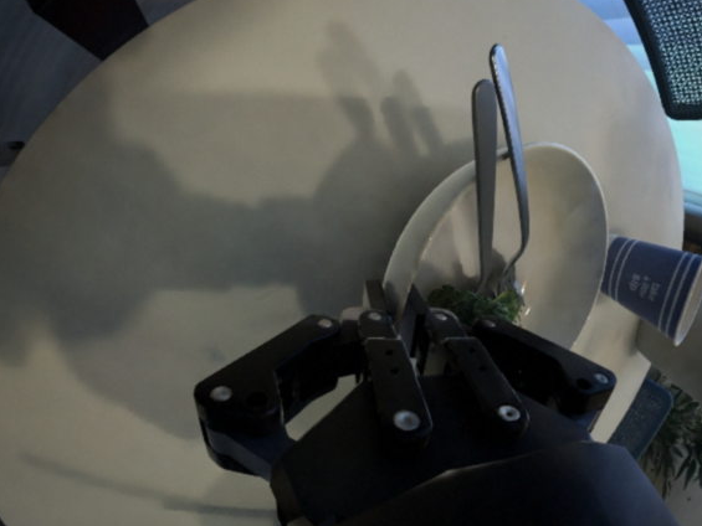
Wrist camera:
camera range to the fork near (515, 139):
5.0 inches
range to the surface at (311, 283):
7.3 inches
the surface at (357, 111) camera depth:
6.4 inches
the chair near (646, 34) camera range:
17.9 inches
